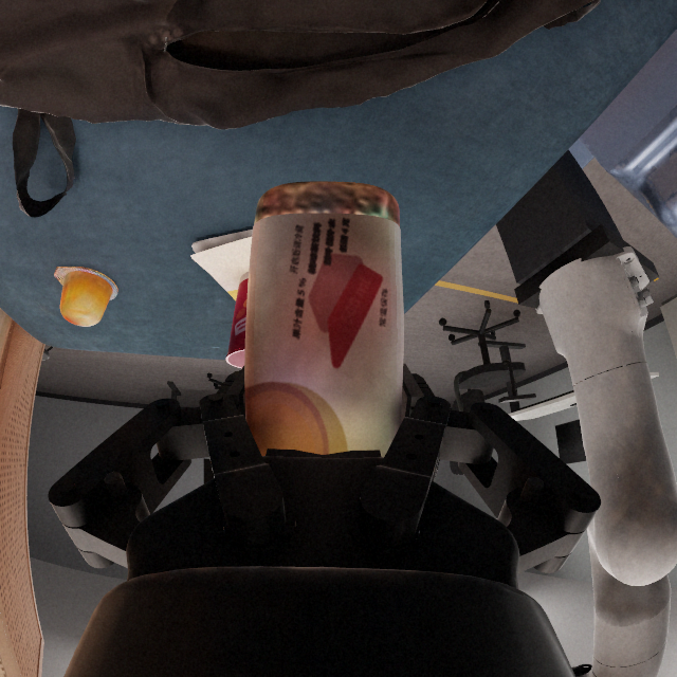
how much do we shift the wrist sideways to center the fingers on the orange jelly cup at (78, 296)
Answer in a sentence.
The left-right offset of the orange jelly cup at (78, 296) with respect to the end effector is 30.8cm left.
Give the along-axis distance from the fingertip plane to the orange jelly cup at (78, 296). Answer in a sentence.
Moving straight along its axis, the tool tip reaches the level of the orange jelly cup at (78, 296) after 19.0cm.
